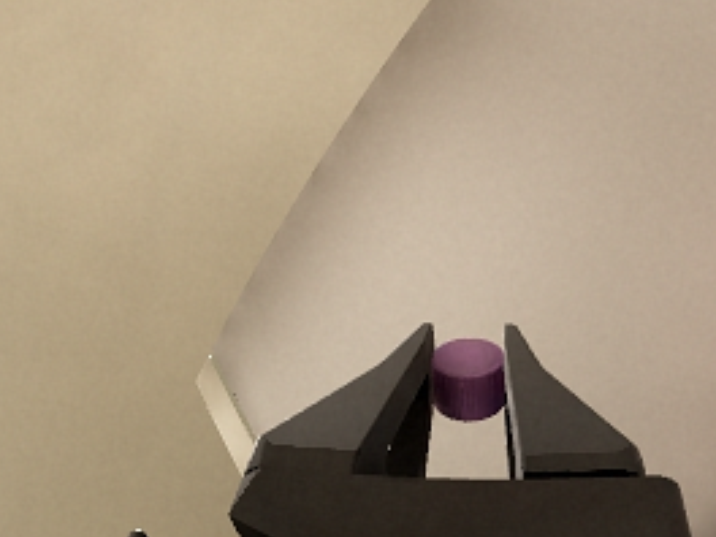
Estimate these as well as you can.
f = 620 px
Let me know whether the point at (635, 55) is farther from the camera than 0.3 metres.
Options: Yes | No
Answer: Yes
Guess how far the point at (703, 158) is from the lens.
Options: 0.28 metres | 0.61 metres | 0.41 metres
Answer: 0.41 metres
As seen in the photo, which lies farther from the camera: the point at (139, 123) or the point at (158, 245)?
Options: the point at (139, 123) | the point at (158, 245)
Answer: the point at (158, 245)
